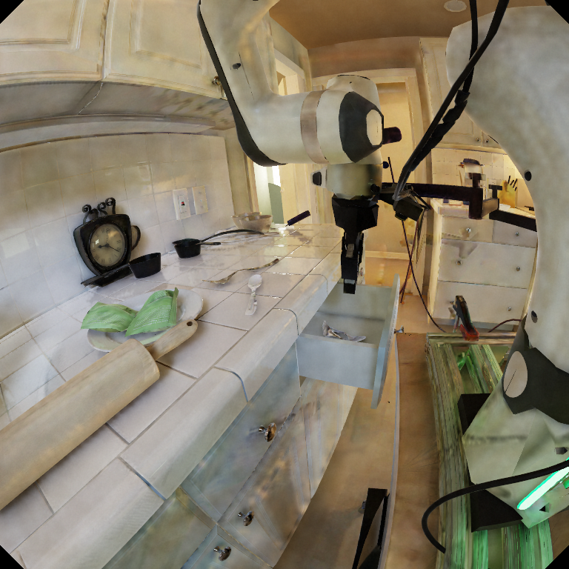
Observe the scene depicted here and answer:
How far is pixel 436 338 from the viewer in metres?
0.399

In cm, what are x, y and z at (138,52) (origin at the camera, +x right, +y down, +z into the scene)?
(-31.8, -50.6, 36.0)

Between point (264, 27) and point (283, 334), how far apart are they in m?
1.186

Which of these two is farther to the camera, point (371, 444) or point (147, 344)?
point (371, 444)

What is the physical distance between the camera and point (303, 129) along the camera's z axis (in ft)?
0.837

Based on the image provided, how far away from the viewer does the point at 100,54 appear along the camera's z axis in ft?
0.938

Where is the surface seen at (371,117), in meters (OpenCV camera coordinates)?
(0.097, -0.187, 0.246)

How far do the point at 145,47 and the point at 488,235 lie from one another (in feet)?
6.389

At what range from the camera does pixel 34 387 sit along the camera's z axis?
248 millimetres

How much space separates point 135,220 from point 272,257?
48.5 cm

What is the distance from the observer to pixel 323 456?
0.767 metres

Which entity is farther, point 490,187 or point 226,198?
point 226,198

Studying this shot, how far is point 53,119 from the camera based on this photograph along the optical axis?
0.366m

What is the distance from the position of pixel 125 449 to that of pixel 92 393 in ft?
0.201

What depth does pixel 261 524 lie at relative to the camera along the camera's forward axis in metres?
0.394

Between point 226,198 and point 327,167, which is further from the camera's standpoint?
point 226,198

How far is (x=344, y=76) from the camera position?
0.275m

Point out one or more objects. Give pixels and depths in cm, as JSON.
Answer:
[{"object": "black clock", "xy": [101, 242], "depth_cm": 61.4}, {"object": "drawer", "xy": [509, 262], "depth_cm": 135.3}, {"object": "black cup", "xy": [138, 265], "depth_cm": 63.8}, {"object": "rolling pin", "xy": [68, 418], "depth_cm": 16.3}, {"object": "green packet", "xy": [112, 316], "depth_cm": 37.5}]
